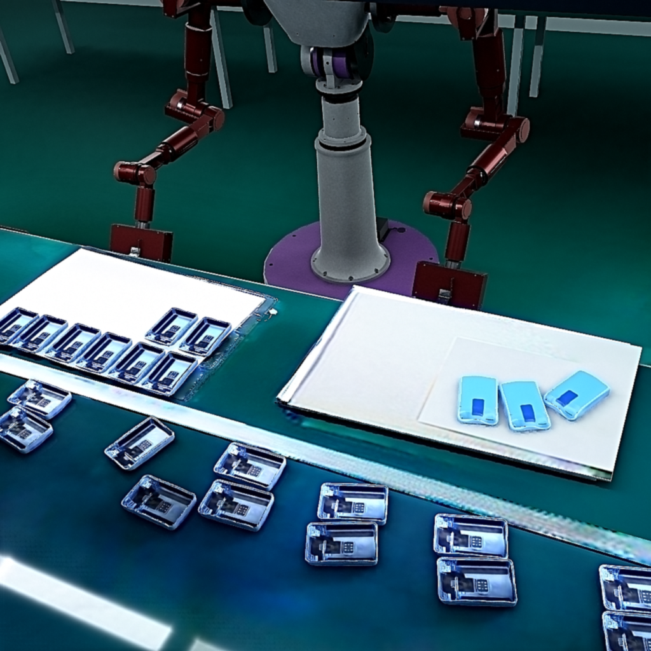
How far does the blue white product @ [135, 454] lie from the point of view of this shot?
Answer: 1194 millimetres
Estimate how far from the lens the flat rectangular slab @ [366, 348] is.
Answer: 1327 millimetres
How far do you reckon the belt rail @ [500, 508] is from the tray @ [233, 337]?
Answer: 603 millimetres
